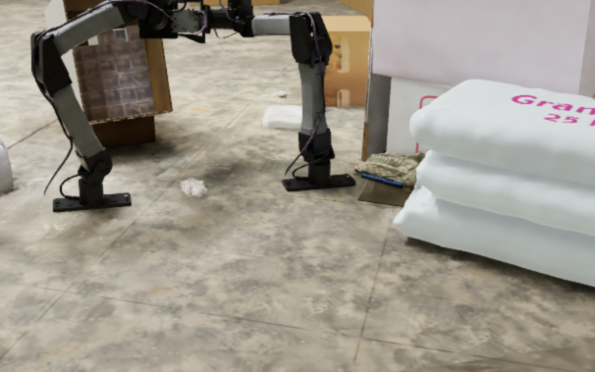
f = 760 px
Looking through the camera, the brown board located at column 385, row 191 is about 6.9ft away.
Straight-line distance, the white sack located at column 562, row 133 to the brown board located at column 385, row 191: 2.0ft.
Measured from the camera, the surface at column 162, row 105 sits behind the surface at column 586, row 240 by 2.6ft.
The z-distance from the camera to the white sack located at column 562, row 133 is 5.2ft.
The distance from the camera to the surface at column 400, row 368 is 4.5ft.
